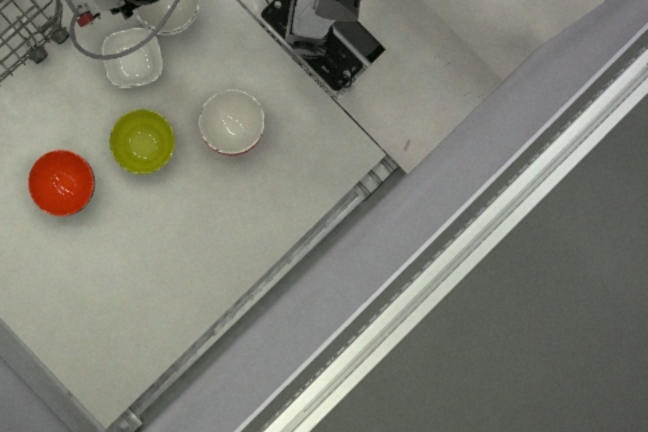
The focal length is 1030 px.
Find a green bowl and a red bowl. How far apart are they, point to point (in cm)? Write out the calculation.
Green bowl: at (130, 139), depth ≈ 183.3 cm
Red bowl: at (48, 183), depth ≈ 181.1 cm
Gap in the image plane ≈ 16.1 cm
Depth gap = 183.3 - 181.1 = 2.2 cm
Straight-line distance = √(gap in the image plane² + depth gap²) = √(16.1² + 2.2²) = 16.2 cm
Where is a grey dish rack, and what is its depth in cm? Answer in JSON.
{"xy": [32, 54], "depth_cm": 177.0}
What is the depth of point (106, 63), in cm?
180.7
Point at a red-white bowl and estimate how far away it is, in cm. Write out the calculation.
Location: (230, 128)
Edges: (208, 145), (254, 98)
Apparent size = √((254 - 208)² + (145 - 98)²) = 66 px
True size ≈ 11.4 cm
Depth = focal length × true size / apparent size = 1030 × 11.4 / 66 = 177.9 cm
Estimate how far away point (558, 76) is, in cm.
117.9
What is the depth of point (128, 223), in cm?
182.9
